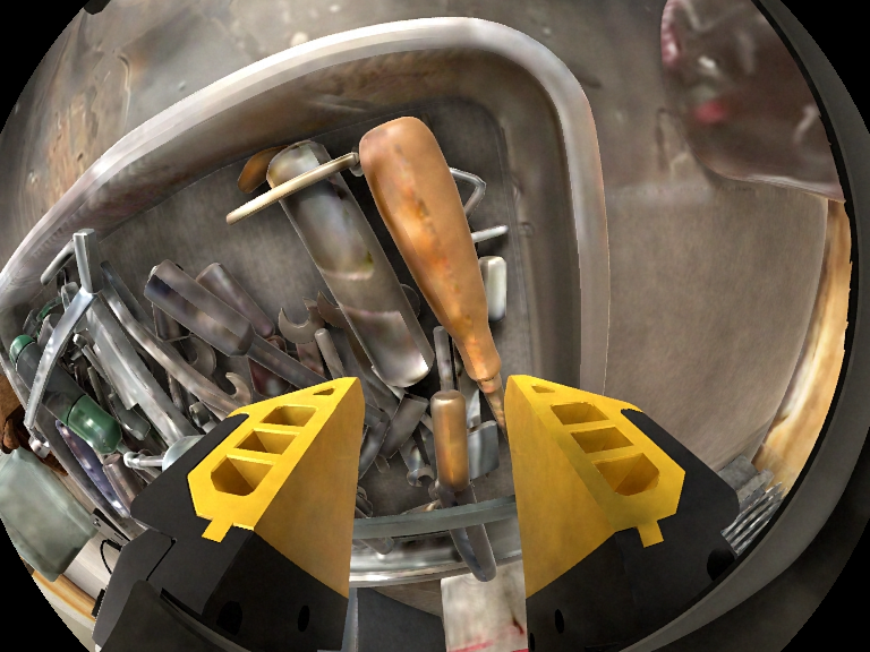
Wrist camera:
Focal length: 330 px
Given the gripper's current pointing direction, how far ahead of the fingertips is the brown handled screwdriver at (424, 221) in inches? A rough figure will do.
1 inch

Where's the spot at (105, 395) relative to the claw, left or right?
Left

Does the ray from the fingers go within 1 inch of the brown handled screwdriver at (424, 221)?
No

